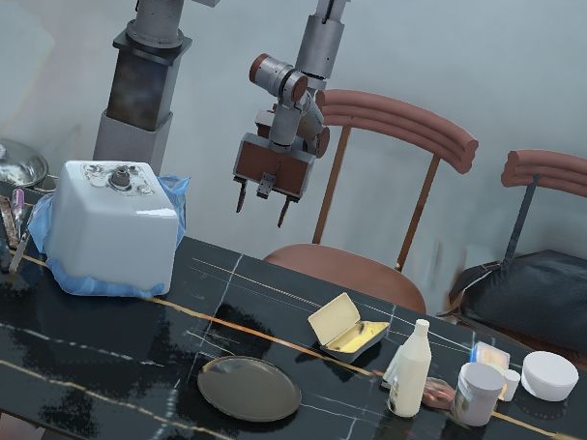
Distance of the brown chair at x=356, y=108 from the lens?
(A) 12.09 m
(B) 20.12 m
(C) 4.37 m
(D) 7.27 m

(C)

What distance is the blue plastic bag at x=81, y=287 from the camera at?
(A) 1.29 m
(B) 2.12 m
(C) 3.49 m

(C)

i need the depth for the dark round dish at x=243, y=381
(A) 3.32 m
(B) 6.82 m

(A)

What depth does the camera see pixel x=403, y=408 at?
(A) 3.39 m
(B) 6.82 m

(A)

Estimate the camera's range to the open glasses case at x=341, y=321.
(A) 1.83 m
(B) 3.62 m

(B)

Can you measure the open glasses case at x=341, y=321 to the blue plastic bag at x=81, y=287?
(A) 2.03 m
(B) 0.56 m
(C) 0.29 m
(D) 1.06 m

(B)

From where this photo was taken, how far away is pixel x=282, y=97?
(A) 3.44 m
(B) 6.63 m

(A)

